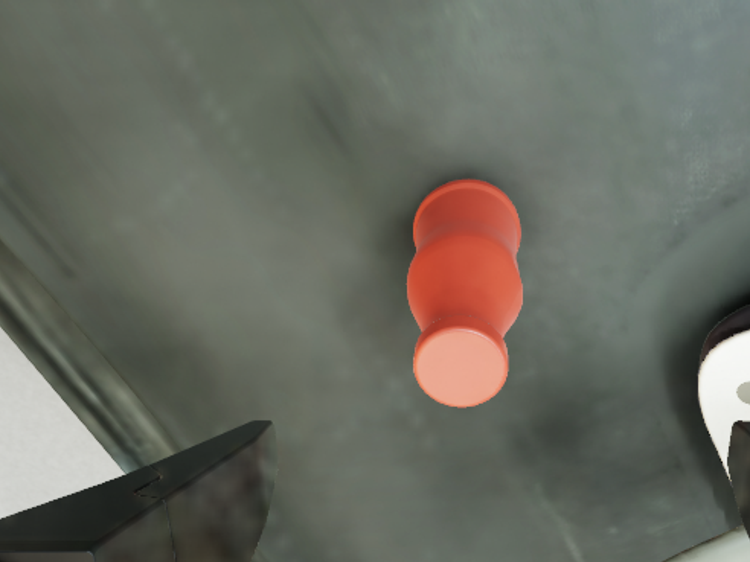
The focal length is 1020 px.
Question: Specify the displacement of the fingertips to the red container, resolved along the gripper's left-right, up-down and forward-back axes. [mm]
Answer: Left 10 millimeters, then up 2 millimeters, then forward 31 millimeters

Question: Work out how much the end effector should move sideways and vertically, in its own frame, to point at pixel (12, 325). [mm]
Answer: Left 144 millimeters, then down 31 millimeters

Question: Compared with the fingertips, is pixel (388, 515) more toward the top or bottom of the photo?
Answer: Bottom

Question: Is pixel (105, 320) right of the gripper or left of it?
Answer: Left

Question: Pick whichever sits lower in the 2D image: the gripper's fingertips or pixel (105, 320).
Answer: The gripper's fingertips

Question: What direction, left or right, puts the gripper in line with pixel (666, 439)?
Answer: Right

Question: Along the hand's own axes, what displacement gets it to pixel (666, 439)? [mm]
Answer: Right 56 millimeters, then down 73 millimeters, then forward 112 millimeters

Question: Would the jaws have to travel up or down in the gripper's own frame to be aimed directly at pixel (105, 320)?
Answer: Down

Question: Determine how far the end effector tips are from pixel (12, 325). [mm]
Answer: Roughly 182 millimeters

